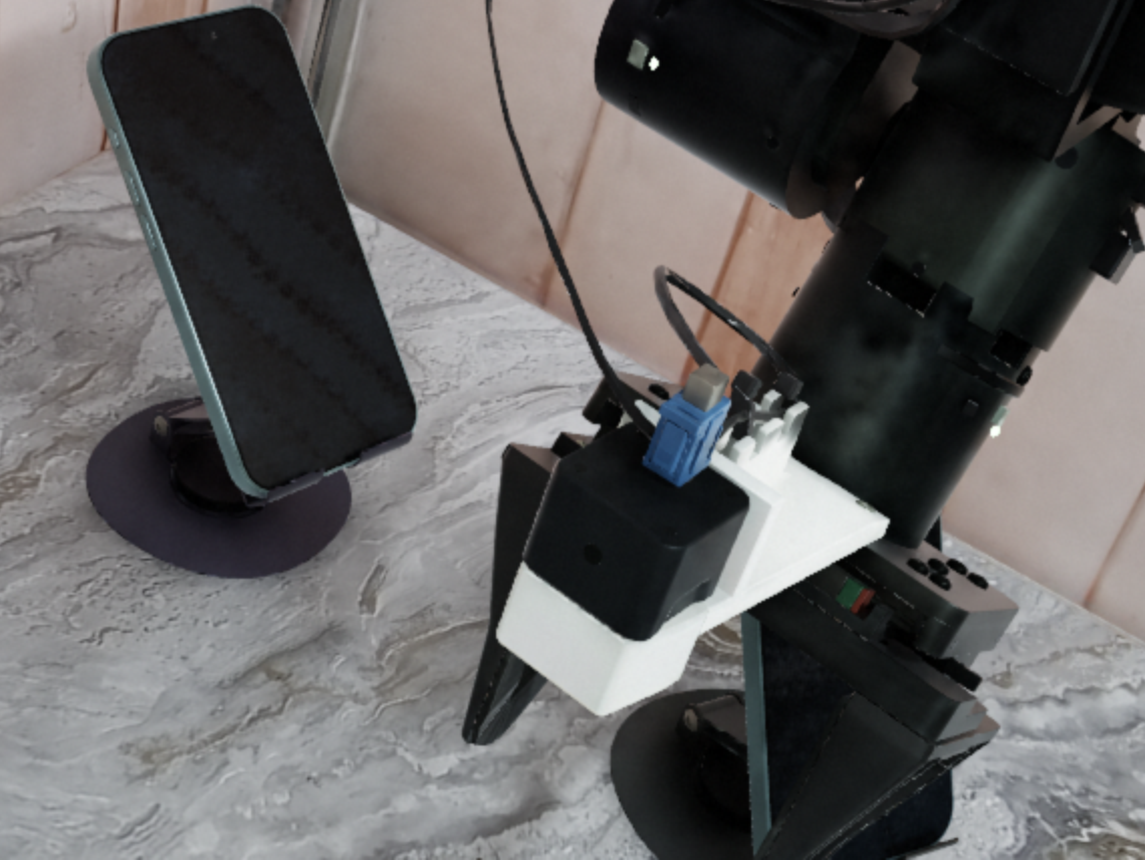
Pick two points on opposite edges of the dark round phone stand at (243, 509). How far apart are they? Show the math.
Actual size ≈ 8.5 cm
Opposite edges: (102, 438), (322, 550)
Apparent size = √((322 − 102)² + (550 − 438)²) = 247 px
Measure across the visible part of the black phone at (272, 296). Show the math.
Actual size ≈ 14.7 cm
Opposite edges: (174, 20), (335, 471)
Apparent size = √((335 − 174)² + (471 − 20)²) = 479 px
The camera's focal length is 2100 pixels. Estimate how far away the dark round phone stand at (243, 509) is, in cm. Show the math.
Distance from the camera = focal length × actual size / apparent size = 2100 × 8.5 / 247 = 72.3 cm
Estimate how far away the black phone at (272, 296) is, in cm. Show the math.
Distance from the camera = focal length × actual size / apparent size = 2100 × 14.7 / 479 = 64.4 cm
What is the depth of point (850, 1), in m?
0.464
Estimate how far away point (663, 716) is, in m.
0.674
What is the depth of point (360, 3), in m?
0.880
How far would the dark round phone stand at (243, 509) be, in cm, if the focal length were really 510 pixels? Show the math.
Distance from the camera = focal length × actual size / apparent size = 510 × 8.5 / 247 = 17.6 cm
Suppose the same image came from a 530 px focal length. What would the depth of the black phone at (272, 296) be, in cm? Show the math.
Distance from the camera = focal length × actual size / apparent size = 530 × 14.7 / 479 = 16.3 cm
